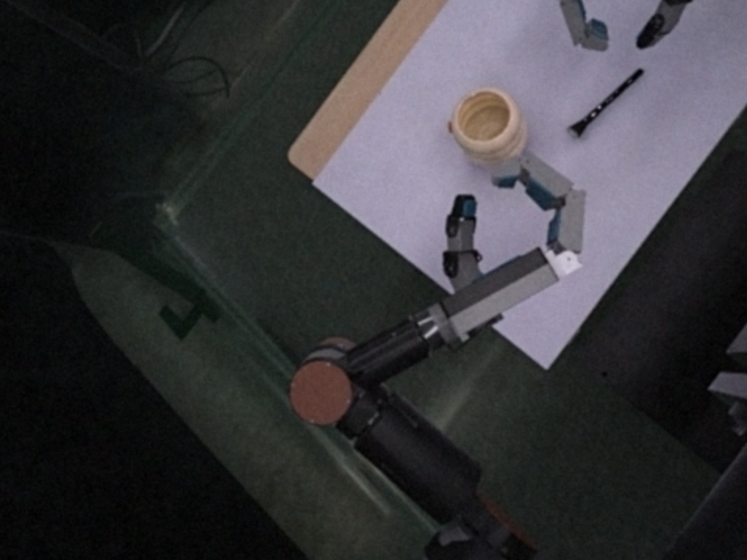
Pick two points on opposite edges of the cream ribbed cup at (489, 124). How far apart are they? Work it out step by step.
Physical size ≈ 10.5 cm
Endpoints: (454, 139), (521, 112)
Size in the image = sqrt((521 - 454)^2 + (139 - 112)^2) = 72 px
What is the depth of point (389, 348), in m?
0.61
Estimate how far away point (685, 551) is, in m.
0.36
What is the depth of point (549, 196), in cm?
60.9
